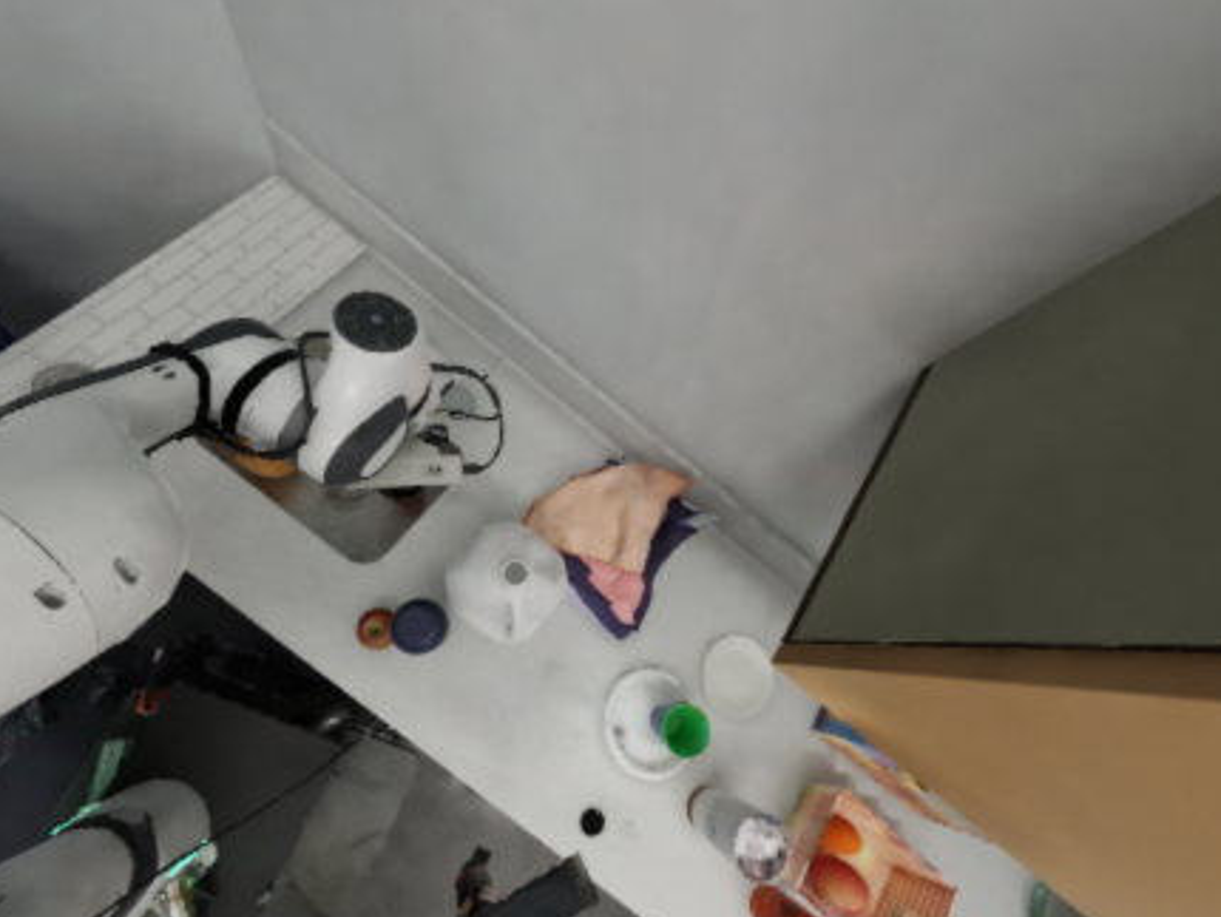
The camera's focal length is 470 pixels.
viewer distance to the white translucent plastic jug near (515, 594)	59 cm
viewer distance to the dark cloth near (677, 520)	82 cm
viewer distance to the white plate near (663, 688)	83 cm
